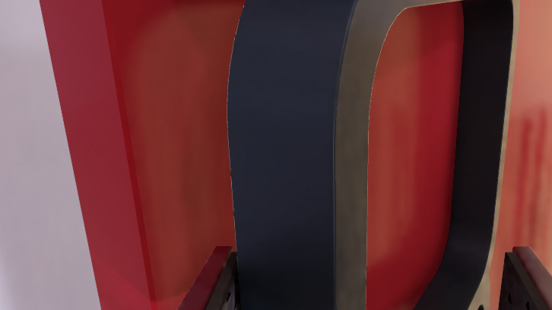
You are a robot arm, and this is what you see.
<question>Which of the spot at (287,17) and the spot at (128,203) is at the greater distance from the camera?</question>
<answer>spot at (128,203)</answer>
<question>The spot at (103,141) and the spot at (128,203): distance? Use cm.</question>
<answer>1.5</answer>
<question>distance camera the spot at (103,141)
Use cm.</question>
<answer>13.3</answer>
